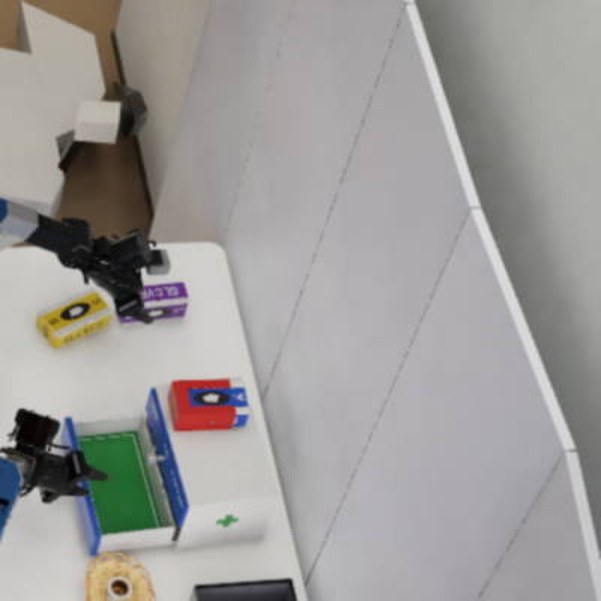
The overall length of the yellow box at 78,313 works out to 0.14 meters.
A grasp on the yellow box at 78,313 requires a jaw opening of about 0.08 meters.
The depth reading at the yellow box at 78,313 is 3.93 meters.
